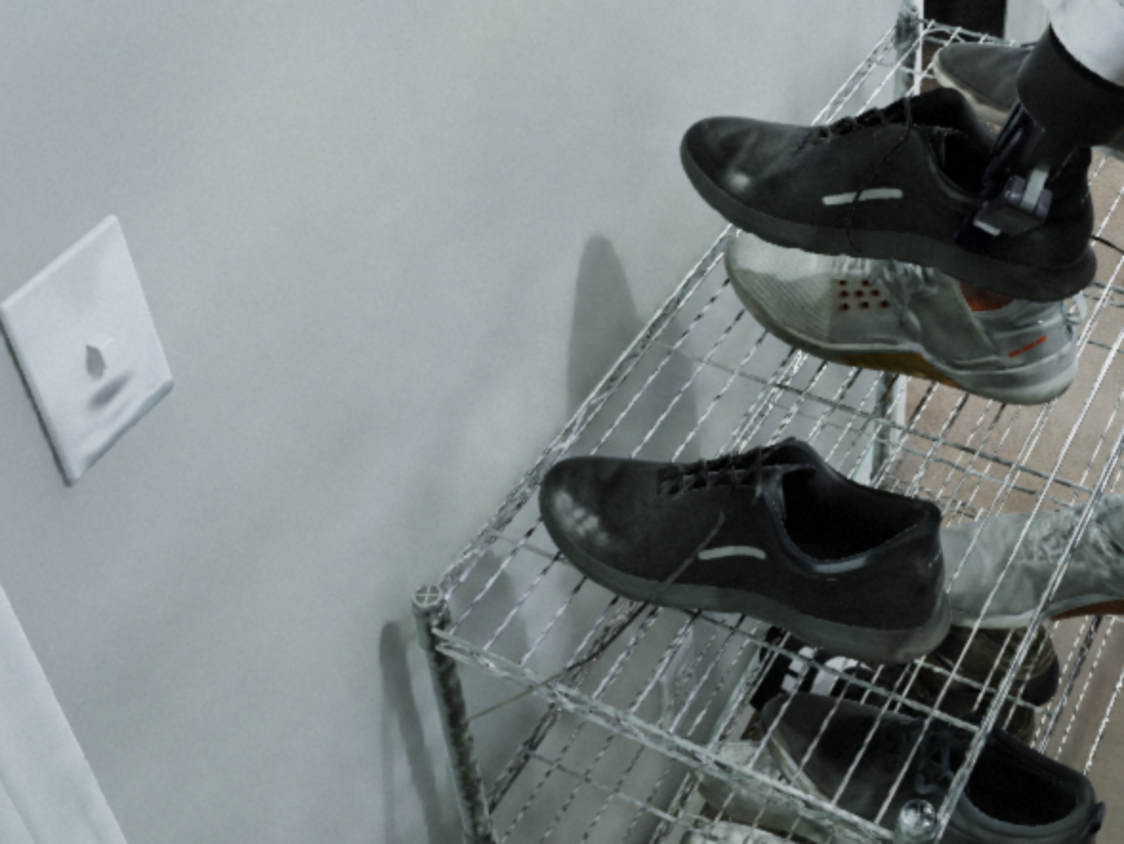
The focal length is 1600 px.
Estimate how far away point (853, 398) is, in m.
2.196
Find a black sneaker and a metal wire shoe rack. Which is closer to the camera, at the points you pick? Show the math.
Black sneaker: pixel (811, 548), depth ≈ 113.4 cm
Metal wire shoe rack: pixel (478, 831), depth ≈ 131.3 cm
Compare the depths: 113.4 < 131.3
Closer to the camera: black sneaker
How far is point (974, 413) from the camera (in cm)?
249.4
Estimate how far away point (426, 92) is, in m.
1.047
